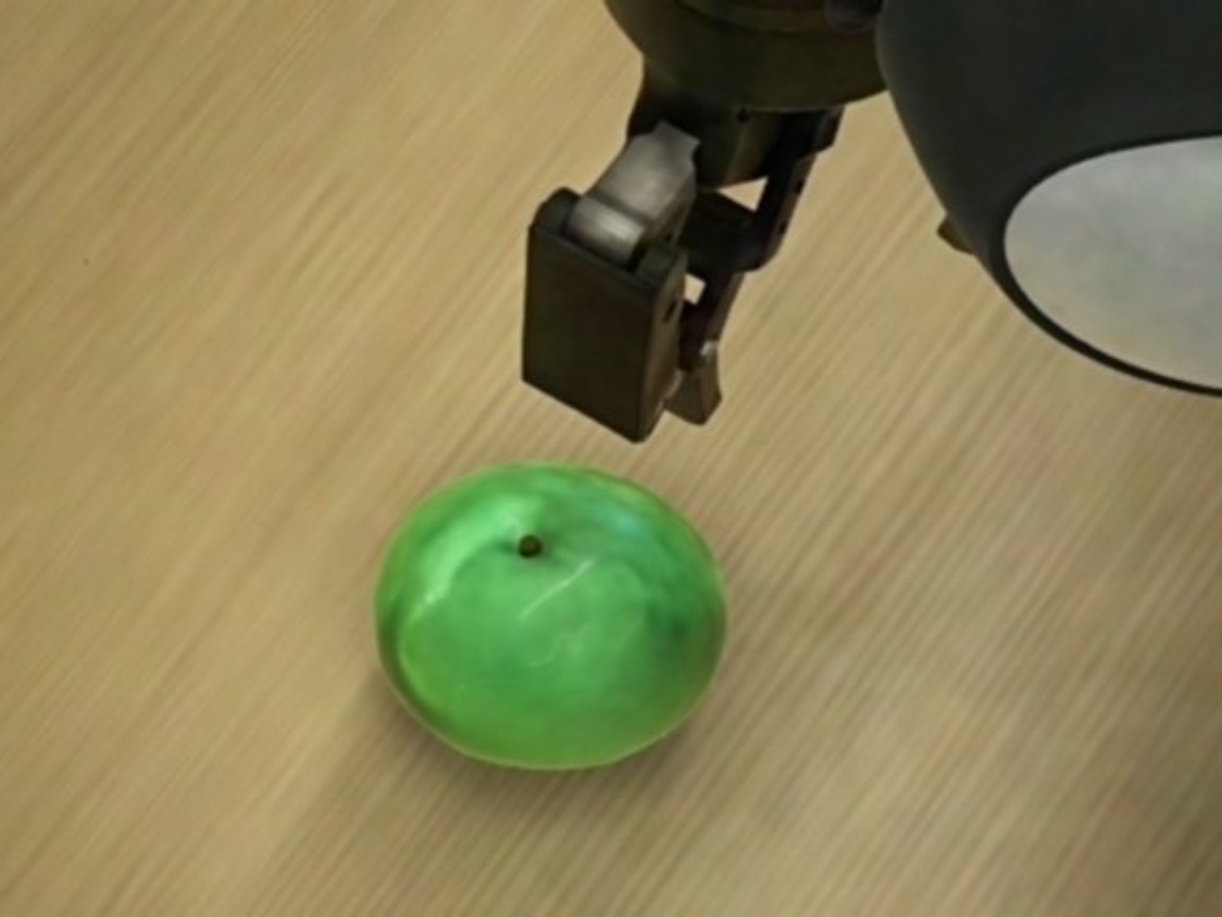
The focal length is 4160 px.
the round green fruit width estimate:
83 mm
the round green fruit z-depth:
953 mm
